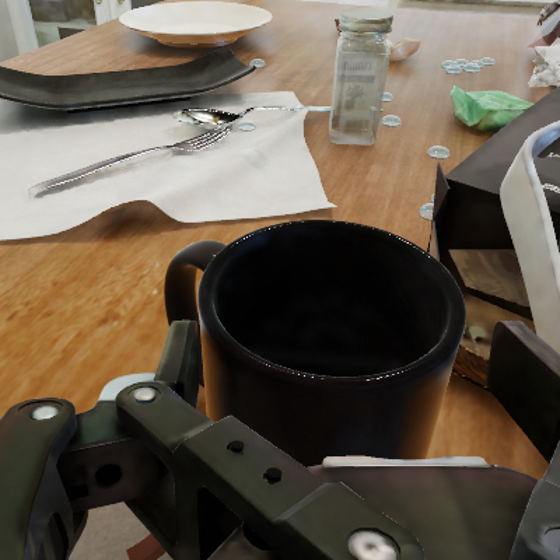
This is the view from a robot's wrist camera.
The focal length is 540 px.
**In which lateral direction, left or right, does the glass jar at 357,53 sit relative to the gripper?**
Right.

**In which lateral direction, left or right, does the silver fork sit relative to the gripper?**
Left.

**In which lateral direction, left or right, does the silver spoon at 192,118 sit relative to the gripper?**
Left.

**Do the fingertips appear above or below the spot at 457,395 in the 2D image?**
Above.

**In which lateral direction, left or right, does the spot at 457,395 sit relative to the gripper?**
Right.

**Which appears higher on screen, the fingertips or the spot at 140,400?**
The fingertips.

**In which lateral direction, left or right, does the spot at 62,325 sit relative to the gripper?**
Left.

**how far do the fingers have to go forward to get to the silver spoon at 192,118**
38.4 cm.

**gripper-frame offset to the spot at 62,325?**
Left by 12.9 cm; down by 4.9 cm; forward by 11.8 cm.

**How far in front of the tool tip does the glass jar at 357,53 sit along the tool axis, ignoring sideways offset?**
32.2 cm.

